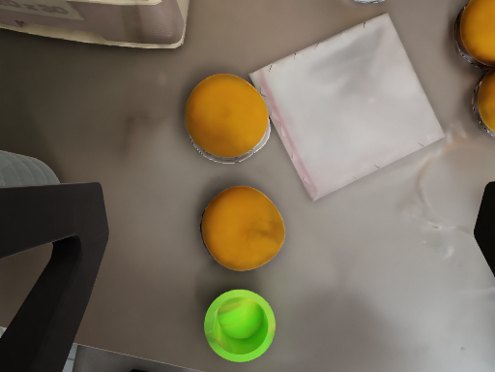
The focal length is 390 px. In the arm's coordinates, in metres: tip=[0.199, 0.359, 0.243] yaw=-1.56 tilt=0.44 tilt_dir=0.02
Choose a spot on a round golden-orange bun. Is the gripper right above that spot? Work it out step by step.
Round golden-orange bun: pixel (248, 242)
Spot straight below the gripper: (258, 202)
Error right in the image ≈ -0.009 m
Error up in the image ≈ -0.041 m
Image right, in the arm's axes = (cos(yaw), sin(yaw)) = (cos(-1.56), sin(-1.56)) = (0.011, -1.000)
Image up, in the arm's axes = (-sin(yaw), cos(yaw)) = (1.000, 0.011)
Move = error right × image right + error up × image up = -0.009 × (0.011, -1.000) + (-0.041) × (1.000, 0.011) = (-0.041, 0.009) m
New position = tip + move = (0.199, 0.359) + (-0.041, 0.009) = (0.158, 0.368) m
Distance to move = √((-0.041)² + 0.009²) = 0.042 m
Lined up (within 0.02 m)? 0.042 ≥ 0.02, so no
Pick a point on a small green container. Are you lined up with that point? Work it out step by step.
Small green container: pixel (233, 338)
Spot straight below the gripper: (258, 202)
Error right in the image ≈ -0.026 m
Error up in the image ≈ -0.146 m
Image right, in the arm's axes = (cos(yaw), sin(yaw)) = (cos(-1.56), sin(-1.56)) = (0.011, -1.000)
Image up, in the arm's axes = (-sin(yaw), cos(yaw)) = (1.000, 0.011)
Move = error right × image right + error up × image up = -0.026 × (0.011, -1.000) + (-0.146) × (1.000, 0.011) = (-0.146, 0.024) m
New position = tip + move = (0.199, 0.359) + (-0.146, 0.024) = (0.053, 0.383) m
Distance to move = √((-0.146)² + 0.024²) = 0.148 m
Lined up (within 0.02 m)? 0.148 ≥ 0.02, so no
